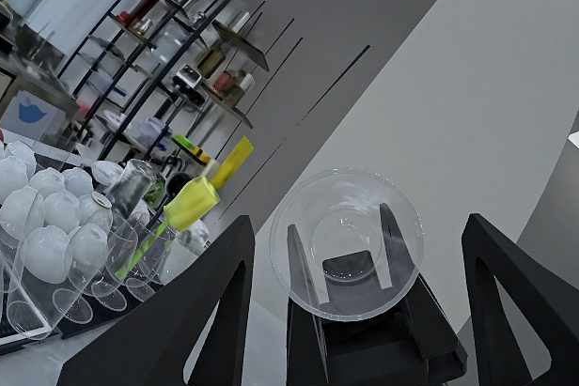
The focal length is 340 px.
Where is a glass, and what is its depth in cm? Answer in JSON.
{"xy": [313, 228], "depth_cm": 16.3}
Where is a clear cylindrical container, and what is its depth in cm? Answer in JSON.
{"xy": [136, 175], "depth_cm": 57.8}
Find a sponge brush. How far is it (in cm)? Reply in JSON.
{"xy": [193, 207], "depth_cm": 42.9}
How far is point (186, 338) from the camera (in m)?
0.059
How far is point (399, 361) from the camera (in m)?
0.150
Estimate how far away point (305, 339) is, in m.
0.143
